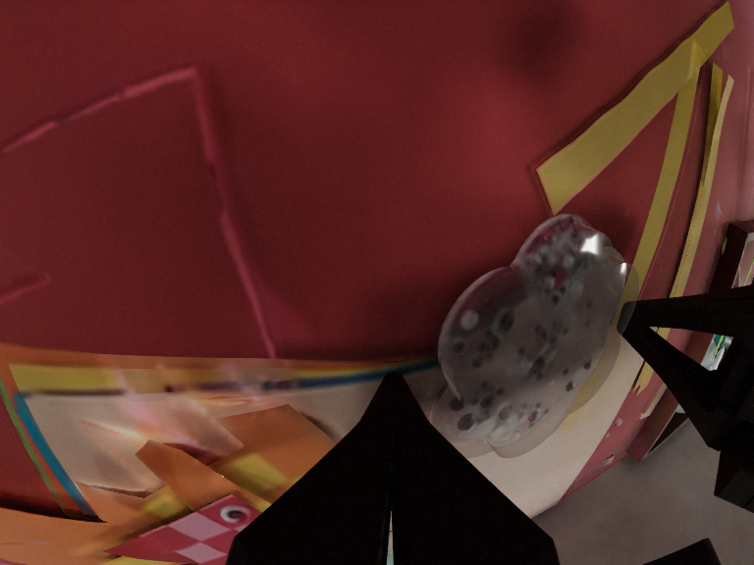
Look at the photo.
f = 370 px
gripper nearer the yellow paper strip near 680,127 vs the long yellow paper strip near 557,183	The long yellow paper strip.
